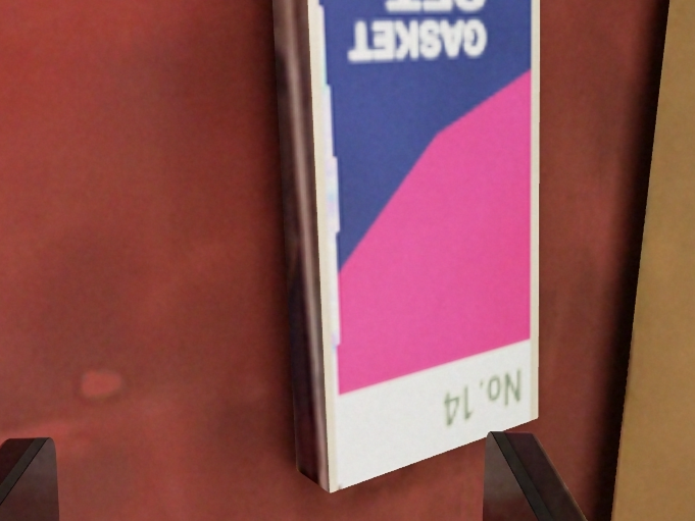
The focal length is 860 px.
<question>Operator question: how far should I jog the arm left/right and up/down to center on the surface at [569, 207]? I need it in inches. A rough figure will do. Reply in plain English.</question>
<answer>Shift it 4 inches right and 0 inches up.</answer>
<question>how far forward must the claw go to be level with the surface at [569, 207]
I need it in inches. A rough figure will do. Reply in plain English.</question>
<answer>9 inches.</answer>
<question>Say how far the tool tip is from the surface at [291, 308]. I need it in inches. A rough figure will do. Reply in plain English.</question>
<answer>6 inches from the fingertips.</answer>
<question>remaining fingertip advance to the surface at [274, 253]? I need it in inches. A rough figure will do. Reply in plain English.</question>
<answer>About 6 inches along the axis.</answer>
